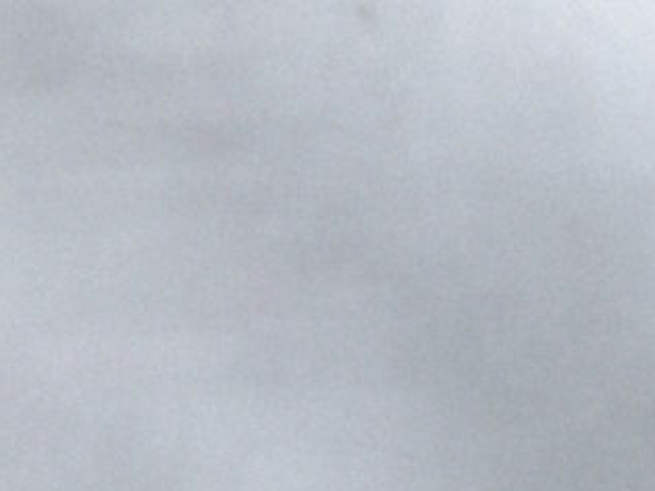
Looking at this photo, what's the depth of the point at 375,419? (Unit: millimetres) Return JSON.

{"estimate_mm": 226}

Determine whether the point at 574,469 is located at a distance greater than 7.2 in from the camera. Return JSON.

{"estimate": true}

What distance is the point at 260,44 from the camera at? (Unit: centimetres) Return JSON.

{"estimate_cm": 23.5}

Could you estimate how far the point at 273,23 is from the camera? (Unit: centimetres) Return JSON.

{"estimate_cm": 23.6}

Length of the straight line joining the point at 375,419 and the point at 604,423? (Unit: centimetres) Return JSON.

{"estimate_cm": 2.7}

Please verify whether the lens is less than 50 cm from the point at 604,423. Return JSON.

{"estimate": true}

